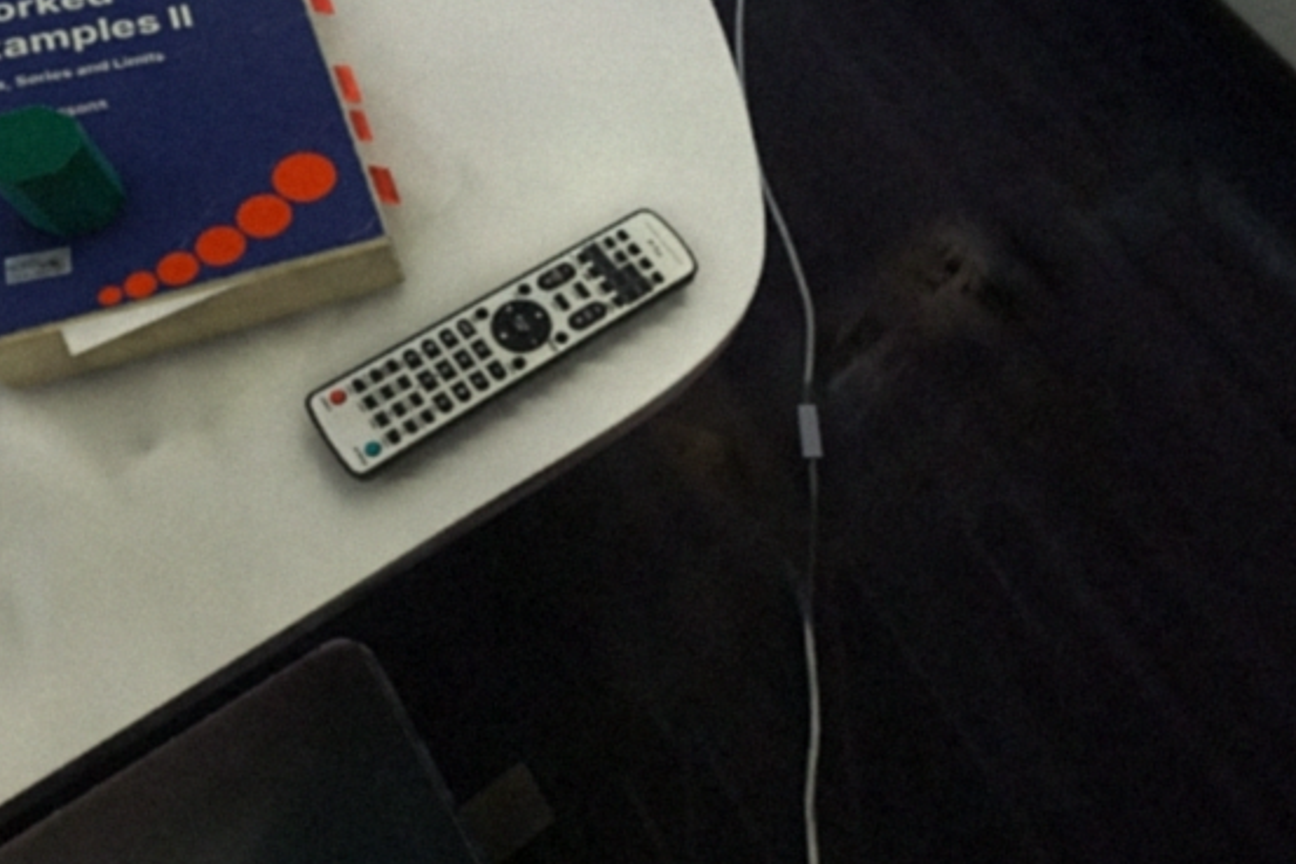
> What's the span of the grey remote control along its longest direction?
0.204 metres
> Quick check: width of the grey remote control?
0.052 metres
